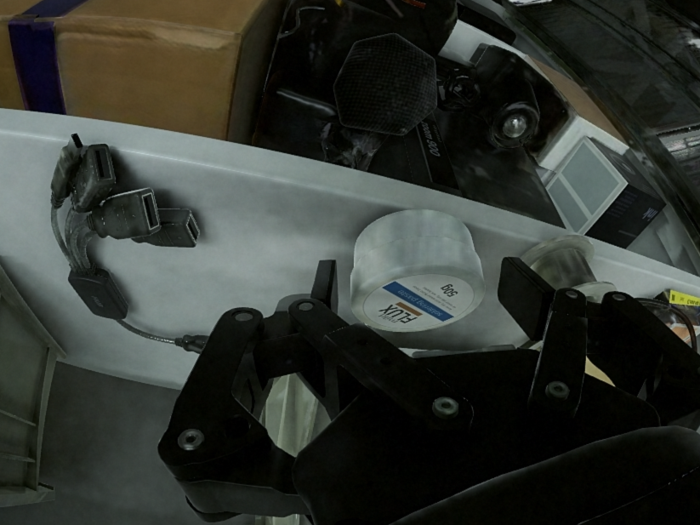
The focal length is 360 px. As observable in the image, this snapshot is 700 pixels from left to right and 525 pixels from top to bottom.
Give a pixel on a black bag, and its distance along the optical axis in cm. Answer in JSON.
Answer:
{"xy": [365, 54], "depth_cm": 29.4}

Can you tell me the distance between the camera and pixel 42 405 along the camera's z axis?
27.7 cm

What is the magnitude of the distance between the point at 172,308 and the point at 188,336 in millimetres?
41

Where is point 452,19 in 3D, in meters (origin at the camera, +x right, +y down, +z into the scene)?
(0.111, -0.273, 0.330)

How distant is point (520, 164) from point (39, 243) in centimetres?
51.2

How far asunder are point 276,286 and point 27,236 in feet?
0.533

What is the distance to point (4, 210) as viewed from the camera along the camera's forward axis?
13.8 cm

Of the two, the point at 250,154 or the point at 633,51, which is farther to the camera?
the point at 633,51

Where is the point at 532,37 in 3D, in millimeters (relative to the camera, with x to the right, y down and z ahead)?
(407, -509, 629)

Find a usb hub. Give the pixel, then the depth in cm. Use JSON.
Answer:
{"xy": [116, 222], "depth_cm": 12.4}

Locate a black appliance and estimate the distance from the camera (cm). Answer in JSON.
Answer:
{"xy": [486, 78], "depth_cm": 40.2}

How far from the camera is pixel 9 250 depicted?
0.168 meters

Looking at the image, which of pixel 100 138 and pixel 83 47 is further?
pixel 83 47

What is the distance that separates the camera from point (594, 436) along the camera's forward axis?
5.7 cm

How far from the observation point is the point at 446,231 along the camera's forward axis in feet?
0.474

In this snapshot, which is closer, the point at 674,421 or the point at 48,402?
the point at 674,421

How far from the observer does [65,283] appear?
0.200 metres

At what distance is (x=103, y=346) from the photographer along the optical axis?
0.978 feet

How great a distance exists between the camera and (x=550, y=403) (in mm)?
60

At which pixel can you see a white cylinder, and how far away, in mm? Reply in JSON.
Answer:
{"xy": [433, 248], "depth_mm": 136}

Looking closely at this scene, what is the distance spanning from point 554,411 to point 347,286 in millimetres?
151
